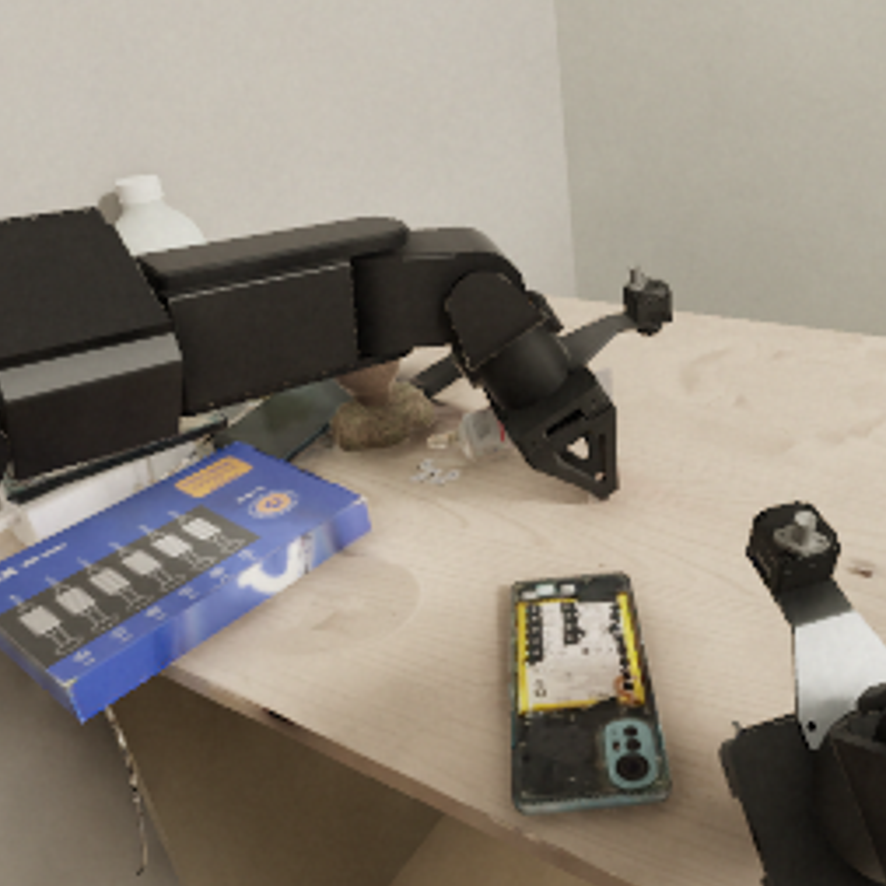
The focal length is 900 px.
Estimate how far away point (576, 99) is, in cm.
126.7
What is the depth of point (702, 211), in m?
1.244
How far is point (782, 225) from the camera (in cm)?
119.4
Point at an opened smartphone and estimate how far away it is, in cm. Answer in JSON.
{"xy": [576, 695], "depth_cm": 46.5}
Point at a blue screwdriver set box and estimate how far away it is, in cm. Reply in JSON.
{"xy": [117, 586], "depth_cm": 55.2}
